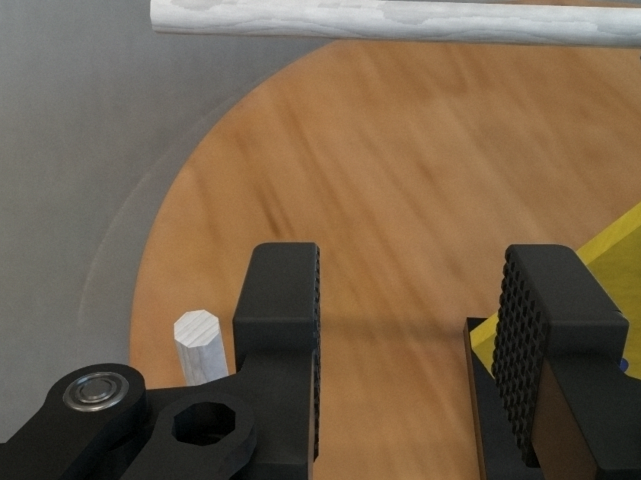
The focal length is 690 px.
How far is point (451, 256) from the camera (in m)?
0.38
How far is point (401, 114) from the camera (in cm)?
46.8
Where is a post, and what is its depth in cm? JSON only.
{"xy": [201, 370], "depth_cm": 25.5}
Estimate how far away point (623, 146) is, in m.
0.45
